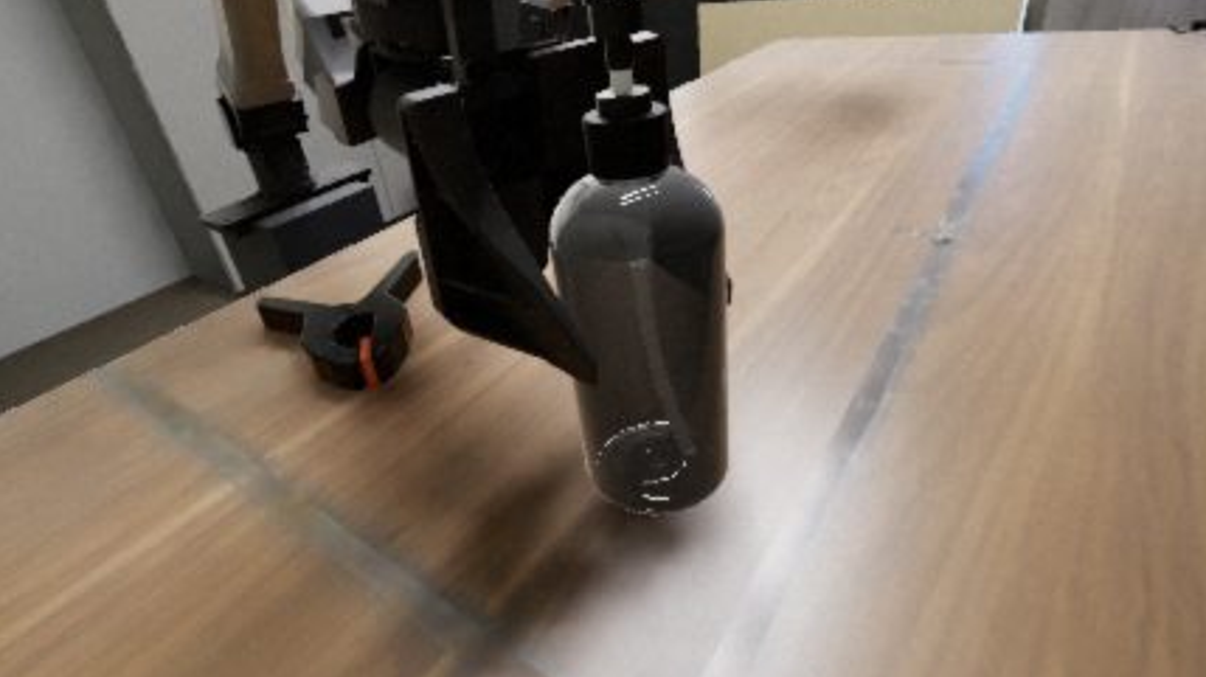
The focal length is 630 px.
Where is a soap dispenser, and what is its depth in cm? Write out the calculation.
Pixel: (670, 459)
Endpoints: (584, 343), (727, 337)
Span in pixels = sqrt((727 - 584)^2 + (343 - 337)^2) = 143 px
Physical span: about 5.7 cm
Distance = focal length * physical span / span in pixels = 630 * 5.7 / 143 = 25.1 cm
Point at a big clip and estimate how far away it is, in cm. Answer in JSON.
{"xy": [380, 360], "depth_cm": 38.9}
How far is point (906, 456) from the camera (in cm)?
29.2
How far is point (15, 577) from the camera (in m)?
0.298
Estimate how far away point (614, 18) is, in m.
0.200
